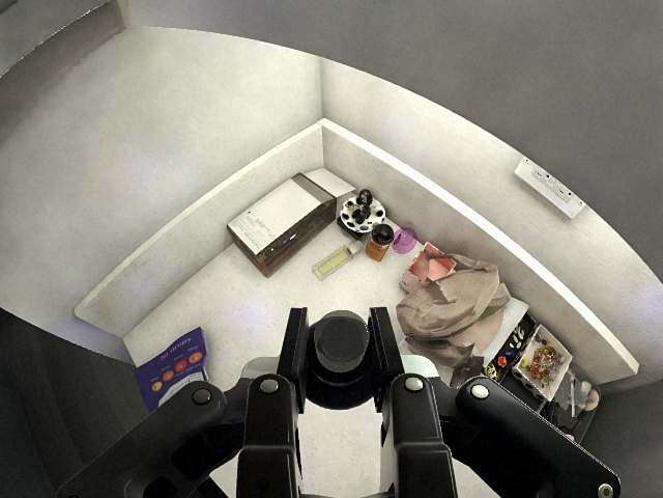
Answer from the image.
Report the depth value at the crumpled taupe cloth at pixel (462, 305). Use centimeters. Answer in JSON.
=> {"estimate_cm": 36.4}
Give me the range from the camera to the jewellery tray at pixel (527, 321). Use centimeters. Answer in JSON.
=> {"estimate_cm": 45.5}
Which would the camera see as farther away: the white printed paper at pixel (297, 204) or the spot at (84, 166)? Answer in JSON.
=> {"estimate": "white printed paper at pixel (297, 204)"}
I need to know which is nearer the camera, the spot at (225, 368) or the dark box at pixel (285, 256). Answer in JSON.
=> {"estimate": "spot at (225, 368)"}
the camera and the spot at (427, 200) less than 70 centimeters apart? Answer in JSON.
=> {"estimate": true}
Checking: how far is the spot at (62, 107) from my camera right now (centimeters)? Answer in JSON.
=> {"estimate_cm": 20.4}
